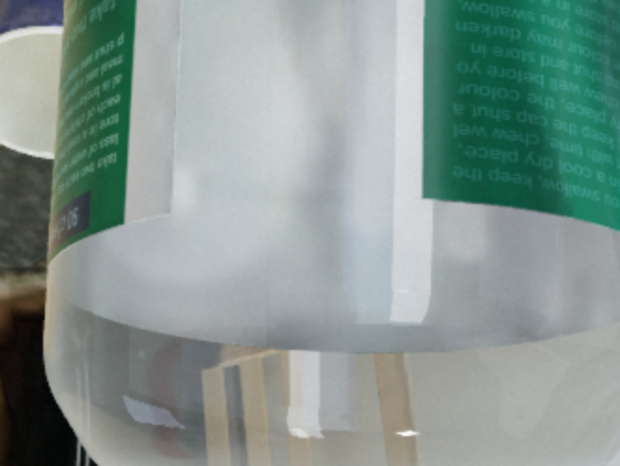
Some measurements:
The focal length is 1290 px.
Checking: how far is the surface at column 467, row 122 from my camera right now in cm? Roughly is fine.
14 centimeters

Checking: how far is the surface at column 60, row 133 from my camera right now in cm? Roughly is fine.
16 centimeters

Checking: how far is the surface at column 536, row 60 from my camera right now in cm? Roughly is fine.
14 centimeters

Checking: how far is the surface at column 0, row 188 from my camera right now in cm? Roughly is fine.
120 centimeters

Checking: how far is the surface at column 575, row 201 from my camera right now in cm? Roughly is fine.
14 centimeters

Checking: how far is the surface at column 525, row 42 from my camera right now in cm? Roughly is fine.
14 centimeters

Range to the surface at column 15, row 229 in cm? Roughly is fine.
125 centimeters

